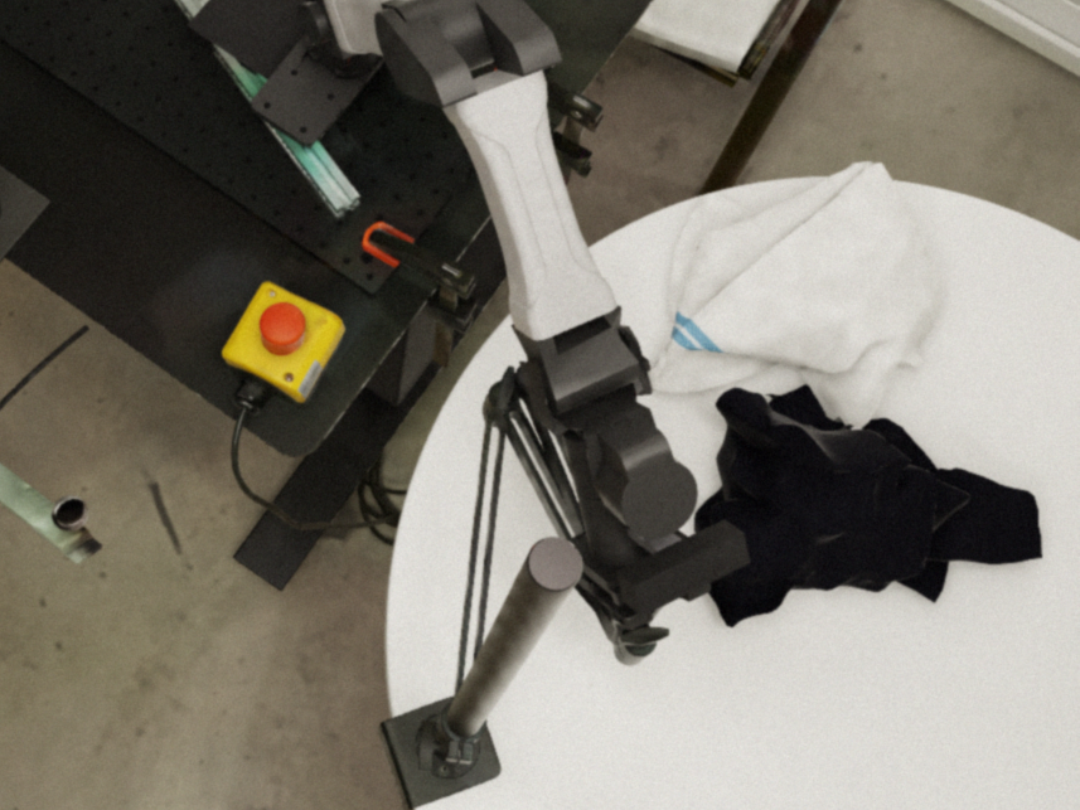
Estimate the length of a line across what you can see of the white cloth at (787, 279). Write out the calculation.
True size ≈ 25.4 cm
Edge pixels: (673, 259), (939, 307)
Size in pixels = √((939 − 673)² + (307 − 259)²) = 270 px
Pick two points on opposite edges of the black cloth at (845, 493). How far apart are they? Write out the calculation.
True size ≈ 25.9 cm
Edge pixels: (695, 511), (984, 477)
Size in pixels = √((984 − 695)² + (511 − 477)²) = 291 px
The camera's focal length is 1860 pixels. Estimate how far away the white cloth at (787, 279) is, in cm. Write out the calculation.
Distance from the camera = focal length × true size ÷ size in pixels = 1860 × 25.4 ÷ 270 = 175.0 cm
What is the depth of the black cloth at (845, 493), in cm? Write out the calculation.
Distance from the camera = focal length × true size ÷ size in pixels = 1860 × 25.9 ÷ 291 = 165.5 cm
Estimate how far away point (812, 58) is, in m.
2.694
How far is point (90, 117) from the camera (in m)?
1.692
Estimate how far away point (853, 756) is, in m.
1.630
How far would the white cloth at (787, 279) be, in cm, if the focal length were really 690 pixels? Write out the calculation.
Distance from the camera = focal length × true size ÷ size in pixels = 690 × 25.4 ÷ 270 = 64.9 cm
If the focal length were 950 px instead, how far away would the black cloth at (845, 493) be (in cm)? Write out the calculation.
Distance from the camera = focal length × true size ÷ size in pixels = 950 × 25.9 ÷ 291 = 84.6 cm
